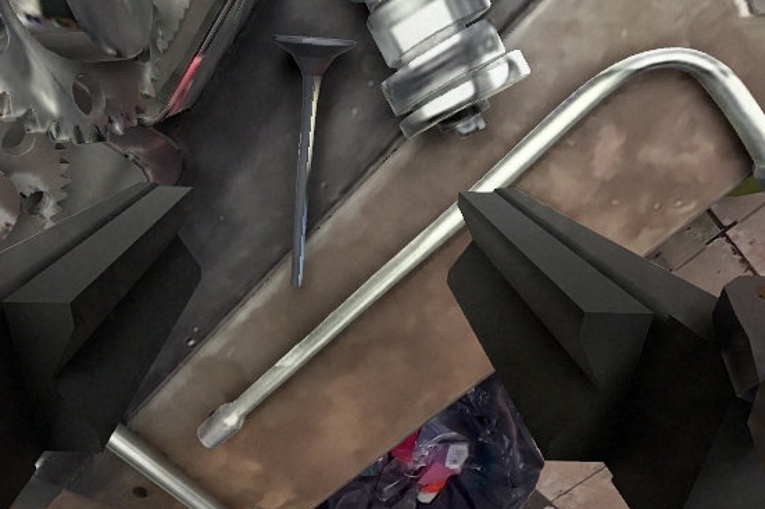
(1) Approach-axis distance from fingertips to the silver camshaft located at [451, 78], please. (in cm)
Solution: approx. 3.9 cm
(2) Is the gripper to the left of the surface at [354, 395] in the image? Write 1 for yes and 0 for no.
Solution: 1
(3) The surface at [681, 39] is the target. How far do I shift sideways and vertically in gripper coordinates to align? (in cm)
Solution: 11.7 cm right, 4.3 cm up
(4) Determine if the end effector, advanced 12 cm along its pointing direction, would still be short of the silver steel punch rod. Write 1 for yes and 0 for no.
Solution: 0
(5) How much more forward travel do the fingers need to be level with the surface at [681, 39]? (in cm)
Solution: approx. 7.1 cm
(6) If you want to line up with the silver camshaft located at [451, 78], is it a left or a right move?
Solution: right
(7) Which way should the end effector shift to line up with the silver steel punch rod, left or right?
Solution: left
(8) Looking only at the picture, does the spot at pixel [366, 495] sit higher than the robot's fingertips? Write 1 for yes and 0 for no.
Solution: 0
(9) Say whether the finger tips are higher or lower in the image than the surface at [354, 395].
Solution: higher
